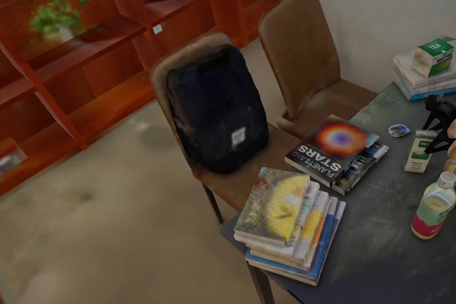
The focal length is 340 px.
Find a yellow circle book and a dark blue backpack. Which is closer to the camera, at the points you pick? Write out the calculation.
Yellow circle book: pixel (270, 224), depth ≈ 80.3 cm
Dark blue backpack: pixel (234, 111), depth ≈ 136.0 cm
Compare the depths: 80.3 < 136.0
Closer: yellow circle book
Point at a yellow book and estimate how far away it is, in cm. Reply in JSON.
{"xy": [302, 246], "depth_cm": 80.0}
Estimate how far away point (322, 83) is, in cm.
171.6
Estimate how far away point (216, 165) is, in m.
1.42
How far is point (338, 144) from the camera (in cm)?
101.2
